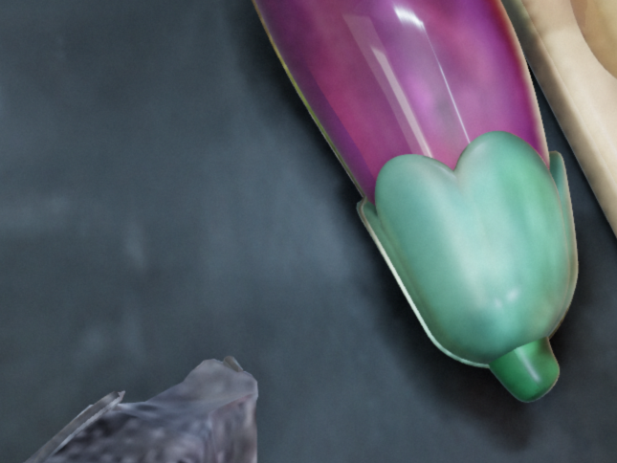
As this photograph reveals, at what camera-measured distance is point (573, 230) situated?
4.64 inches

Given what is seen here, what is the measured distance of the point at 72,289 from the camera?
0.458 feet

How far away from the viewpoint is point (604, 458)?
4.96 inches

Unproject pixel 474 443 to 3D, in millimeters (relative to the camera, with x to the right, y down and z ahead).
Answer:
(24, 31, 128)

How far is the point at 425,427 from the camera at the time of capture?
129mm

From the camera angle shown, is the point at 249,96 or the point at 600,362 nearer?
the point at 600,362

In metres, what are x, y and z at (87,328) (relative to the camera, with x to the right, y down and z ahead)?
(-0.033, 0.015, 0.137)

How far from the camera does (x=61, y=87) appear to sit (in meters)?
0.154

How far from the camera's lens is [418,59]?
0.383 ft

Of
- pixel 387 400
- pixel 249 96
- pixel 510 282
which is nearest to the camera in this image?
pixel 510 282

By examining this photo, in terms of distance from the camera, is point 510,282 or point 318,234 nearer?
point 510,282

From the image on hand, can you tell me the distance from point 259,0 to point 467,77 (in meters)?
0.036

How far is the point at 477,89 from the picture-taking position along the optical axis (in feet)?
0.381

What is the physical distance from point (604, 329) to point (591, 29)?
0.056m

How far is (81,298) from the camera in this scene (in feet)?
0.456

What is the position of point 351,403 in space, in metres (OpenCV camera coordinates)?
(0.006, 0.025, 0.131)

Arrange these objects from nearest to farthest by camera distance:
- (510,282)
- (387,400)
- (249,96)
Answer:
(510,282), (387,400), (249,96)

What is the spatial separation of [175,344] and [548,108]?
0.073m

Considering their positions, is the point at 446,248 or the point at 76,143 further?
the point at 76,143

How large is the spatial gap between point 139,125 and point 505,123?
0.064 m

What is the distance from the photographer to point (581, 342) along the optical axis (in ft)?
0.435
